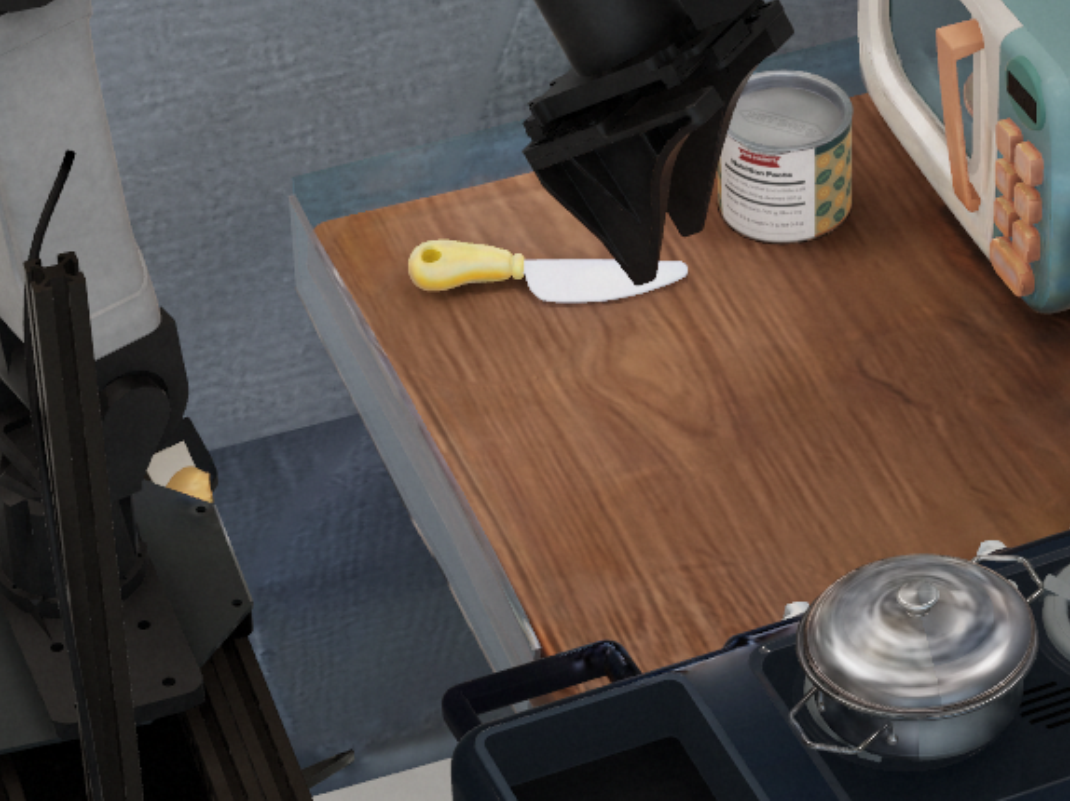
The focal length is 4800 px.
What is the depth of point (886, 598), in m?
1.96
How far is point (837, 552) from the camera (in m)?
2.13
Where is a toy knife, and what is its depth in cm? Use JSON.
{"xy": [485, 263], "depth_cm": 228.8}
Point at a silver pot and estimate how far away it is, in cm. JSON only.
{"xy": [912, 746], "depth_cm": 193.9}
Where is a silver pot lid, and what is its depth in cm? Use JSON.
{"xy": [947, 641], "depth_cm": 194.3}
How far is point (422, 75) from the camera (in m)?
2.53
